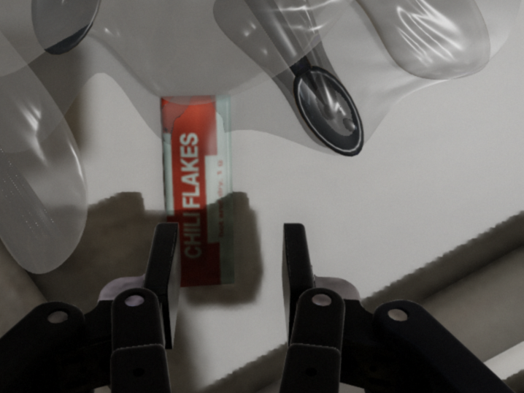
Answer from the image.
(1) What lateral offset do the fingertips have to make up to be aligned with the red spice packet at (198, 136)? I need it in centimeters.
Solution: left 1.3 centimetres
(2) Align with the spot at (198, 366): left or right?
Solution: left
(3) How far are the gripper fingertips from the spot at (474, 82)? I need it in centimeters.
Solution: roughly 10.9 centimetres
(4) find the forward offset of the red spice packet from the fingertips along the gripper's axis
I need it in centimeters.
Solution: roughly 3.6 centimetres
(5) If the gripper were to line up with the spot at (468, 169), would it shift left or right?
Solution: right
(6) Going 7 centimetres along the direction the fingers point: short of the spot at (468, 169) still? True or false?
Solution: false
(7) The red spice packet: does the gripper go up or down in its camera picture to point straight at it?
Solution: up
